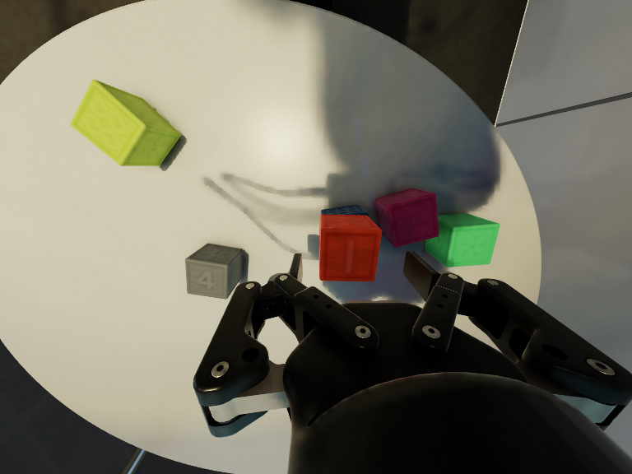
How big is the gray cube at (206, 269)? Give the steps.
Physical size ≈ 7.8 cm
Edge pixels: (185, 266), (241, 274)
Size in the image = √((241 - 185)² + (274 - 266)²) = 57 px
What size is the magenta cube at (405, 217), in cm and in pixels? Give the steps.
Physical size ≈ 7.0 cm
Edge pixels: (379, 224), (436, 209)
Size in the image = √((436 - 379)² + (224 - 209)²) = 59 px
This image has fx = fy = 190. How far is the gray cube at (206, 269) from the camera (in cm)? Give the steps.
Distance = focal length × physical size / size in the image = 190 × 7.8 / 57 = 26.0 cm
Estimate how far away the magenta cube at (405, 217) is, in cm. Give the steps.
Distance = focal length × physical size / size in the image = 190 × 7.0 / 59 = 22.5 cm
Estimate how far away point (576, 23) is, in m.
0.58
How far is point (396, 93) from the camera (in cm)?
22.1
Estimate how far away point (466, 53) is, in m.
0.77
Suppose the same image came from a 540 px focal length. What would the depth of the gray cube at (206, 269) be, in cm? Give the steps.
Distance = focal length × physical size / size in the image = 540 × 7.8 / 57 = 73.9 cm
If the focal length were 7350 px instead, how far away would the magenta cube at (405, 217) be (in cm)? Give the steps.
Distance = focal length × physical size / size in the image = 7350 × 7.0 / 59 = 872.0 cm
